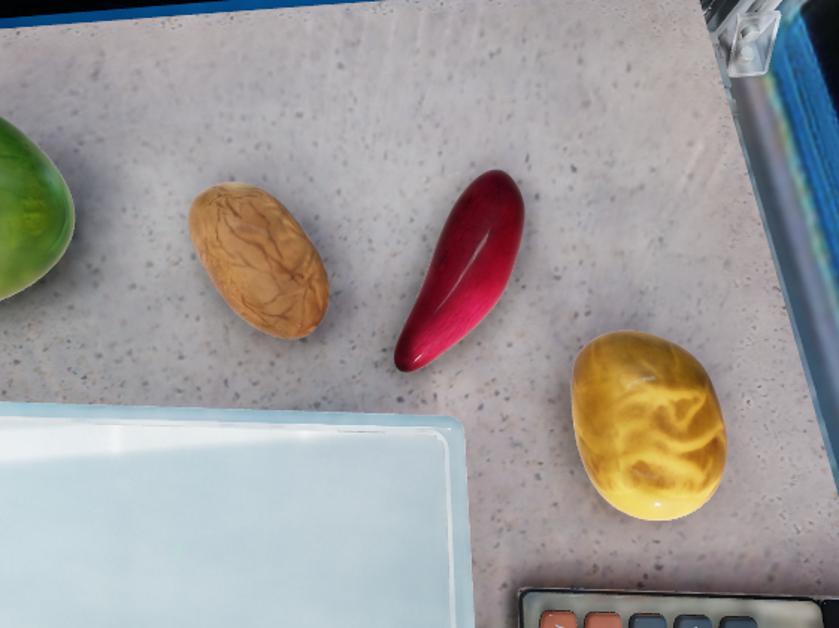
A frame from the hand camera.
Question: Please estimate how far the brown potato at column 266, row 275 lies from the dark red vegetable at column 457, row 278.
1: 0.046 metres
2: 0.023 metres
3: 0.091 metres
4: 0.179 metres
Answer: 3: 0.091 metres

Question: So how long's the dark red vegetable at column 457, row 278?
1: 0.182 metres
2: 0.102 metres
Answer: 2: 0.102 metres

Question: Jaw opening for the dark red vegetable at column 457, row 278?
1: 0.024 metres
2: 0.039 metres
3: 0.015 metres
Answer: 2: 0.039 metres

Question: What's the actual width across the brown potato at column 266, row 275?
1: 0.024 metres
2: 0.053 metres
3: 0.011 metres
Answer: 2: 0.053 metres

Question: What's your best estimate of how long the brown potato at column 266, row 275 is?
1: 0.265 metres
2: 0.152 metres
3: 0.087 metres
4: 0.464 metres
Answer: 3: 0.087 metres

